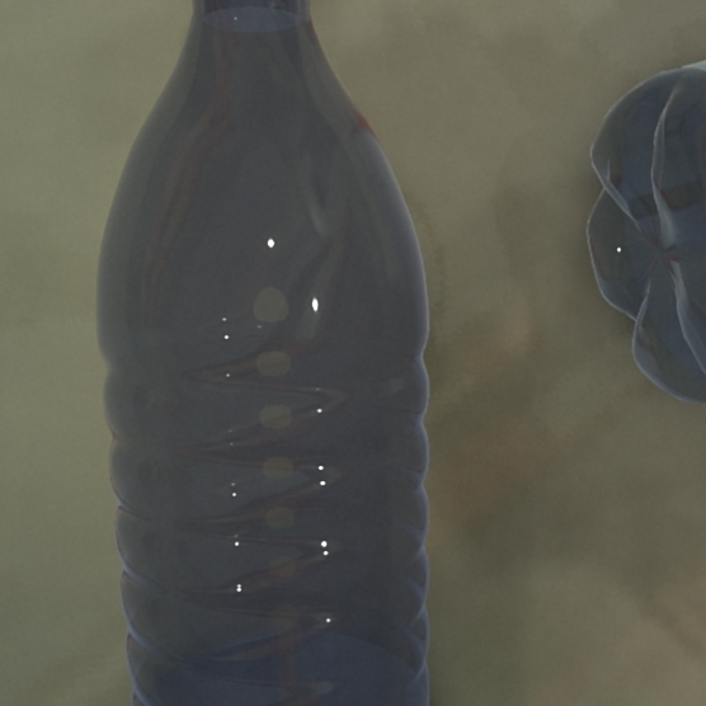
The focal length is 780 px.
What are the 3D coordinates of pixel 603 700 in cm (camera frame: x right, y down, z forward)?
(8.4, 11.6, 25.6)

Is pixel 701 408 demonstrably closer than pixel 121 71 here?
No

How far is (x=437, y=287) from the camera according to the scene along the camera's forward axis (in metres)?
0.23

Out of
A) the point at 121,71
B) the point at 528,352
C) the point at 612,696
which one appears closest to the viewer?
the point at 121,71

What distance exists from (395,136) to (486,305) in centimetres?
5.5

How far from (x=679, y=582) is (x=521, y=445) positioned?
0.07m

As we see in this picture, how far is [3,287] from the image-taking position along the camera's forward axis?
0.727ft

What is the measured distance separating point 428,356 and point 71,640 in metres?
0.14

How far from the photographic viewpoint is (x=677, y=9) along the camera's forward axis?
0.22 meters

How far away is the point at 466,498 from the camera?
0.24 m

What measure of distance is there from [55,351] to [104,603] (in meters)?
0.08

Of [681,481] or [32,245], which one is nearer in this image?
[32,245]

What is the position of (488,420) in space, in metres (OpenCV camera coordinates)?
(0.041, 0.021, 0.238)

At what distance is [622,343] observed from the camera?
23.7cm

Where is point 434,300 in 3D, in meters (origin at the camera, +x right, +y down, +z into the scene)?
(0.024, -0.015, 0.231)

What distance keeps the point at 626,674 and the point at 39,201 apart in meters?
0.23

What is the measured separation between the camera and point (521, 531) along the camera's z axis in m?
0.24

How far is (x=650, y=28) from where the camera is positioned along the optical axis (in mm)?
223

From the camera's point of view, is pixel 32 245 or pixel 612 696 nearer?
pixel 32 245

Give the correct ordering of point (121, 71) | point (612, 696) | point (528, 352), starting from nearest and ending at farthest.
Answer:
point (121, 71) < point (528, 352) < point (612, 696)

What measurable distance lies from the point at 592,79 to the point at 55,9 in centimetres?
14.6

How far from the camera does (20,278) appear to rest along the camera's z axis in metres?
0.22

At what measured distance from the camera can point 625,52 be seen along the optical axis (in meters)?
0.22
